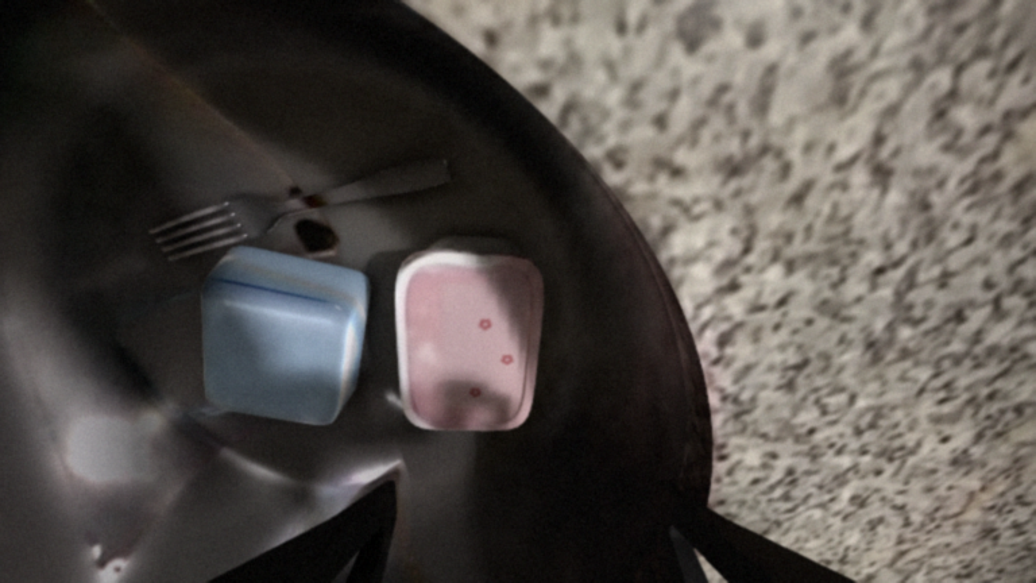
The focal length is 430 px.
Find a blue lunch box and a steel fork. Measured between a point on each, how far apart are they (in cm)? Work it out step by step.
Blue lunch box: at (266, 307), depth ≈ 22.6 cm
Steel fork: at (254, 224), depth ≈ 24.1 cm
Difference across the image ≈ 4.8 cm
Depth difference = 24.1 - 22.6 = 1.5 cm
Straight-line distance = √(difference across the image² + depth difference²) = √(4.8² + 1.5²) = 5.0 cm
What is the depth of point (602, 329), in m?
0.246
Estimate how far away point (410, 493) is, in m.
0.334
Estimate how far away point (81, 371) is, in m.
0.250
